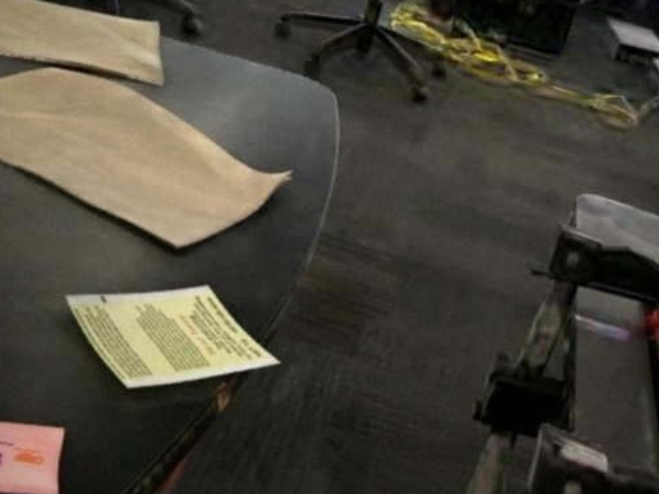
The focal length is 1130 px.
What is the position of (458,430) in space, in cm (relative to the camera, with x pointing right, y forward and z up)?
(26.0, 226.7, -37.0)

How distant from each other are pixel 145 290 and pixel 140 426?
0.292 ft

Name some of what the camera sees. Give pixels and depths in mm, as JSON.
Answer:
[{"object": "yellow packet", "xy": [183, 337], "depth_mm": 430}, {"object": "tan paper", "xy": [89, 132], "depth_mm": 570}]

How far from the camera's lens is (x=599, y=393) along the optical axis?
538 millimetres

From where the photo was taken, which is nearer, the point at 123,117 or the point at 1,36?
the point at 123,117

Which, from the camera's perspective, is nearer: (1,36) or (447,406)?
(1,36)

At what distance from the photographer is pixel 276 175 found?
0.578 meters

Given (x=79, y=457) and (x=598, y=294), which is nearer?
(x=79, y=457)

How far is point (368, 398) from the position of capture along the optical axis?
2279 millimetres

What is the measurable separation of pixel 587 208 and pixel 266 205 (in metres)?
0.285

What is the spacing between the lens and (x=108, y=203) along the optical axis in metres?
0.512

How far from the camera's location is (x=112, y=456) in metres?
0.366

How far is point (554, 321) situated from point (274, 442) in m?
1.500

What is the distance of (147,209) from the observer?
1.698 ft

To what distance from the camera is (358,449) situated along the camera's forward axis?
83.33 inches

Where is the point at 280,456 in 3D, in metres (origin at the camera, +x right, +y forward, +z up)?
(-0.089, 2.033, -0.377)

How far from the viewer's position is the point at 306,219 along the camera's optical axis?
0.560 m

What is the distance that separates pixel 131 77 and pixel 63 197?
165 millimetres
